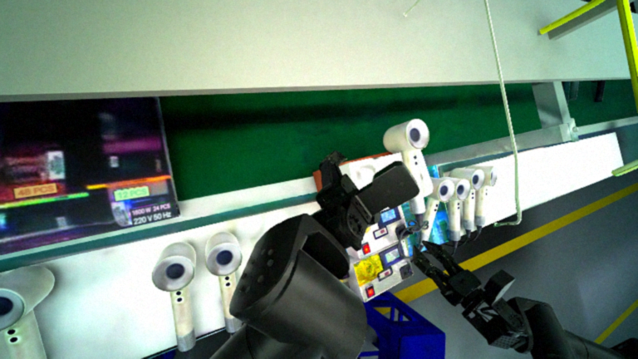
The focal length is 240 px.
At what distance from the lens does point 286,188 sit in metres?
0.72

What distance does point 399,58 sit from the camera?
1.244 ft

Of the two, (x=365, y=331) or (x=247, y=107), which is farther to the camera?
(x=247, y=107)

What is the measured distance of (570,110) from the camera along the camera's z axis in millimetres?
1426

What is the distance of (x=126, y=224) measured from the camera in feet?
1.75

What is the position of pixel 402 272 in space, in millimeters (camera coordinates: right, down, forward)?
(263, 291, 755)

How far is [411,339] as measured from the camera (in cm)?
111.9

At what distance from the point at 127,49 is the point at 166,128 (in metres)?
0.43

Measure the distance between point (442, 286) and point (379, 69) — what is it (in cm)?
54.6

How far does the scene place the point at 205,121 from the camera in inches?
25.98

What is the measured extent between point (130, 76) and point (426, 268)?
70.8 centimetres

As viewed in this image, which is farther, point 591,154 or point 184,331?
point 591,154

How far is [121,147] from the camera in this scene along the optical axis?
544 millimetres

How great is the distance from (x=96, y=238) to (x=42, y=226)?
9.0 centimetres

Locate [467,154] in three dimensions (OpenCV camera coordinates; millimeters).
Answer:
(485, -80, 785)

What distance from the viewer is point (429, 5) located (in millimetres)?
418

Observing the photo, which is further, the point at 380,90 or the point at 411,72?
the point at 380,90
